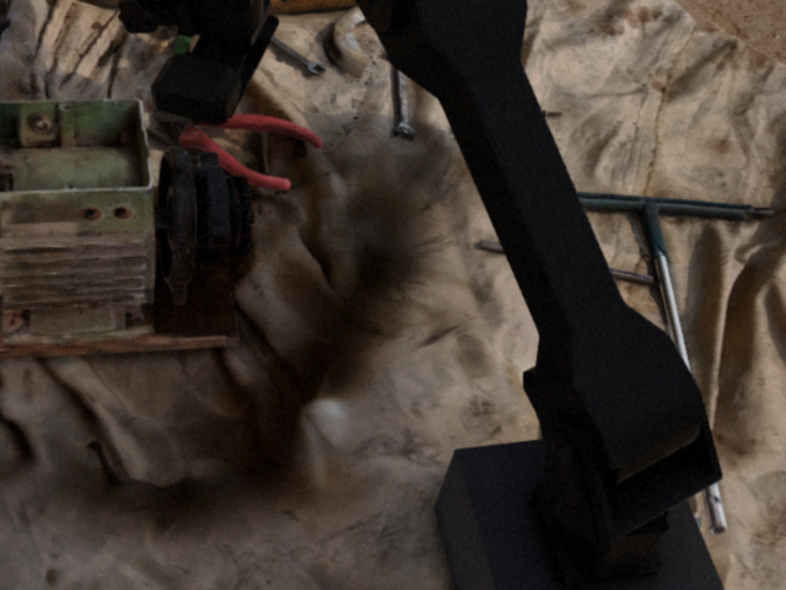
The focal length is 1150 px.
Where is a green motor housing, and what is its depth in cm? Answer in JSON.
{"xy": [71, 200], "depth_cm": 76.3}
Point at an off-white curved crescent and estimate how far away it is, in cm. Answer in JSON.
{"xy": [339, 35], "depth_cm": 108.7}
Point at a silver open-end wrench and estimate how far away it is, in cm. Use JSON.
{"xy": [410, 134], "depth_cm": 104.2}
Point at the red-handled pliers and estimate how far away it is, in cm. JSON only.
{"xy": [233, 166], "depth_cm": 98.0}
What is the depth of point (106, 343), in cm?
86.5
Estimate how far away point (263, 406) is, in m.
0.85
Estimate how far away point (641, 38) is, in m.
1.16
